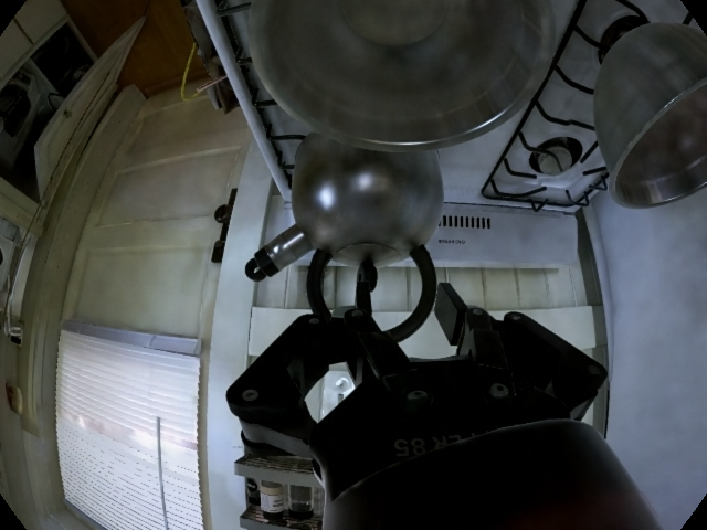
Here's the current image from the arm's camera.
(1) When you look at this picture and think about how far things are from the camera, which would you say is nearer, the spot at column 276, row 359 or the spice jar located at column 301, row 501?
Solution: The spot at column 276, row 359.
(2) Would you say the spot at column 307, row 106 lies more than 8 centimetres from where the camera is? Yes or no?
Solution: Yes.
(3) From the camera's point of view, is the spot at column 598, row 261 or the black burner grate located at column 555, row 66 farther away?
Solution: The spot at column 598, row 261.
